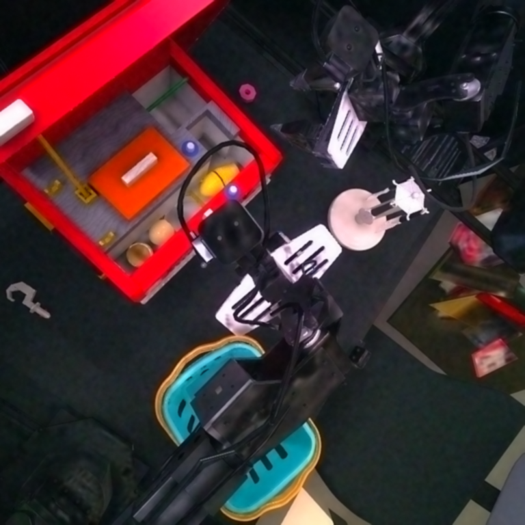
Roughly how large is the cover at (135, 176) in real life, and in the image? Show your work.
True size ~ 12.1 cm
Edges: (108, 201), (170, 144)
Size in the image = sqrt((170 - 108)**2 + (201 - 144)**2) = 84 px
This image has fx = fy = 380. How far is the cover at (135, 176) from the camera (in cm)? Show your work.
Distance = focal length * true size / size in the image = 380 * 12.1 / 84 = 54.7 cm
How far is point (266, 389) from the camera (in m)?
0.270
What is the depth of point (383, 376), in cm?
103.3
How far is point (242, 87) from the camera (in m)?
0.803
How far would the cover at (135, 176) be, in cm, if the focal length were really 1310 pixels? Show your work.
Distance = focal length * true size / size in the image = 1310 * 12.1 / 84 = 188.7 cm
